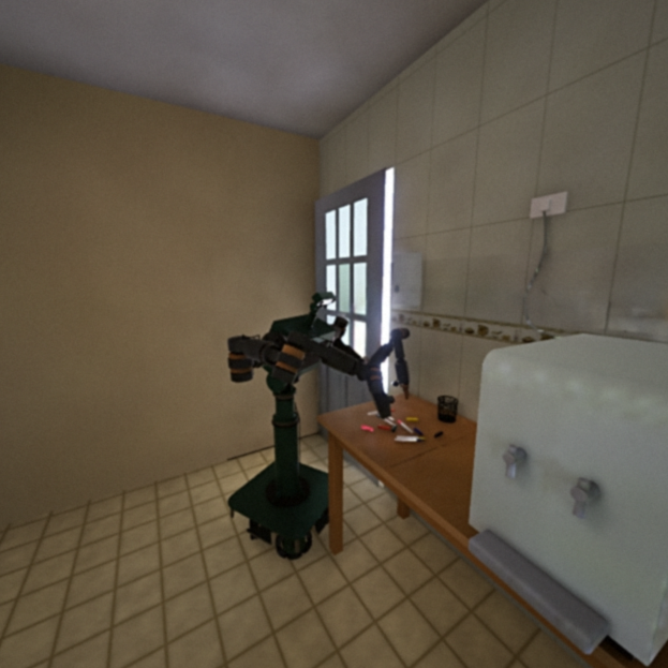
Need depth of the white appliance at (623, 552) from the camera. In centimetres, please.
Approximately 53.3 centimeters.
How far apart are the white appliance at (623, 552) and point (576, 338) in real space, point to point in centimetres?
Somewhere around 51.2 centimeters.
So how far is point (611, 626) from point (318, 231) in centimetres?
Close to 238.8 centimeters.
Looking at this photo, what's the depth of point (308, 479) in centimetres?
Close to 179.3 centimeters.
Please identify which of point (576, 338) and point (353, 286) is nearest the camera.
Point (576, 338) sits closer.
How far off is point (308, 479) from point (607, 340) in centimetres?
Approximately 155.0 centimeters.
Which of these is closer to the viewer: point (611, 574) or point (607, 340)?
Point (611, 574) is nearer.
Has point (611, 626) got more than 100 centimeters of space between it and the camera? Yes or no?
No.
